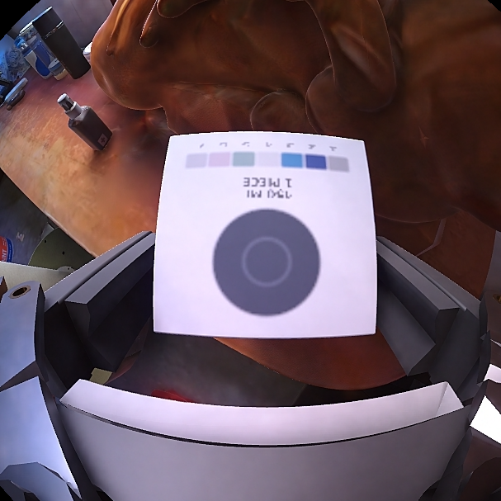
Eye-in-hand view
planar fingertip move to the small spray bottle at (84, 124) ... left by 28.0 cm / up by 13.8 cm
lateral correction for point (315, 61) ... right
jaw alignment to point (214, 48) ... left by 4.6 cm / up by 16.2 cm
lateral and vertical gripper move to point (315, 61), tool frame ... right by 4.1 cm / up by 12.6 cm
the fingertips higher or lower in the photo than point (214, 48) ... lower
